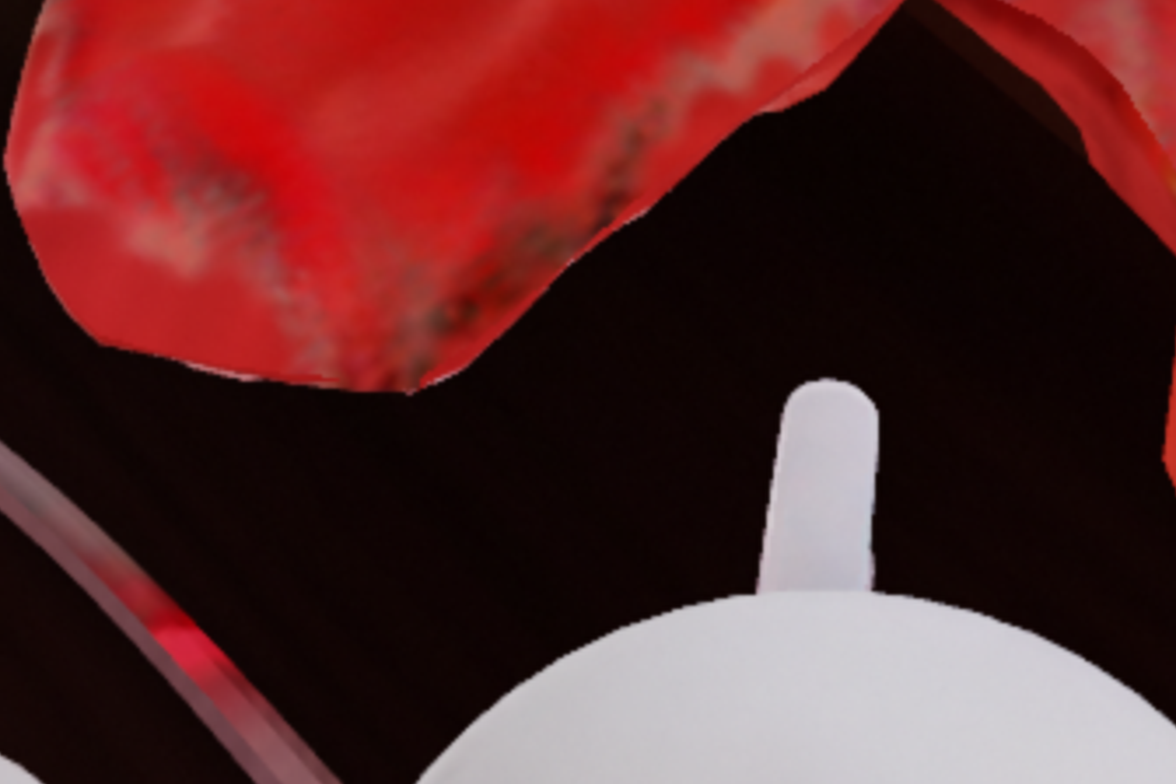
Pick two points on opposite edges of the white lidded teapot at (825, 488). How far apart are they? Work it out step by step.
True span ≈ 1.1 cm
Endpoints: (773, 487), (874, 490)
Span in the image = √((874 - 773)² + (490 - 487)²) = 101 px
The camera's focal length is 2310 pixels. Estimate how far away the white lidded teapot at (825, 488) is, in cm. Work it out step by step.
Depth = focal length · true span / span in the image = 2310 · 1.1 / 101 = 25.2 cm
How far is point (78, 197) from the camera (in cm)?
27.7
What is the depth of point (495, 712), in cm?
22.4
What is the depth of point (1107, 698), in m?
0.23
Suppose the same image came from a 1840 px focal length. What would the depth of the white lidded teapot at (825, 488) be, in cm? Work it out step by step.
Depth = focal length · true span / span in the image = 1840 · 1.1 / 101 = 20.0 cm
